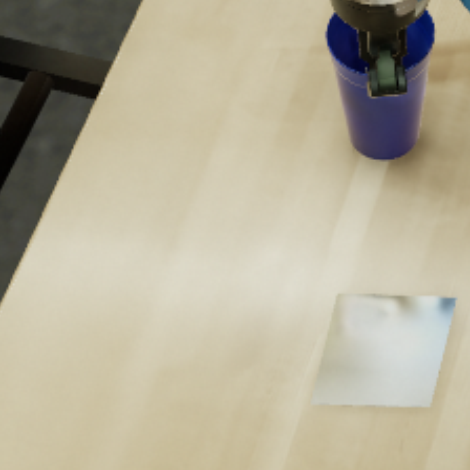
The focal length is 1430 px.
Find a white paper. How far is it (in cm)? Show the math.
Pixel: (393, 343)
Opposite edges: (323, 348), (442, 352)
Size in pixels = √((442 − 323)² + (352 − 348)²) = 119 px
True size ≈ 9.7 cm
Depth = focal length × true size ÷ size in pixels = 1430 × 9.7 ÷ 119 = 116.6 cm
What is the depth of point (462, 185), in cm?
126.1
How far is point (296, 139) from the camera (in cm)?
131.9
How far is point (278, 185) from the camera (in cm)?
129.6
